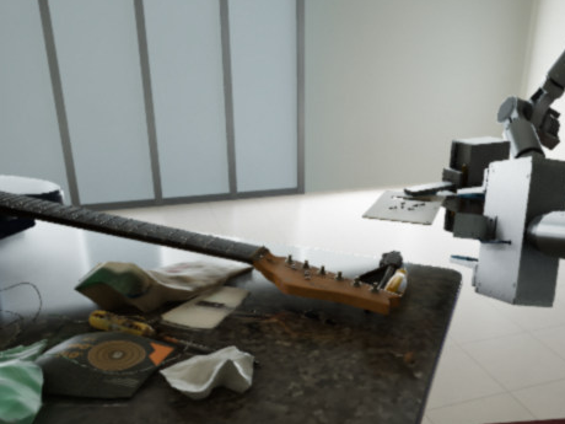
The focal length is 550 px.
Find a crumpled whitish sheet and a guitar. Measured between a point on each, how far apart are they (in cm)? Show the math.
Crumpled whitish sheet: at (213, 371), depth: about 55.8 cm
Guitar: at (17, 209), depth: about 79.8 cm
Offset across the image: about 38.5 cm
Depth offset = 79.8 - 55.8 = 24.0 cm
Straight-line distance = sqrt(offset across the image^2 + depth offset^2) = sqrt(38.5^2 + 24.0^2) = 45.4 cm
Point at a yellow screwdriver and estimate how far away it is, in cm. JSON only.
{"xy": [139, 329], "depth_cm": 63.8}
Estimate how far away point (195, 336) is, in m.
0.655
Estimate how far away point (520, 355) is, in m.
2.077
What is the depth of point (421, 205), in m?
0.762
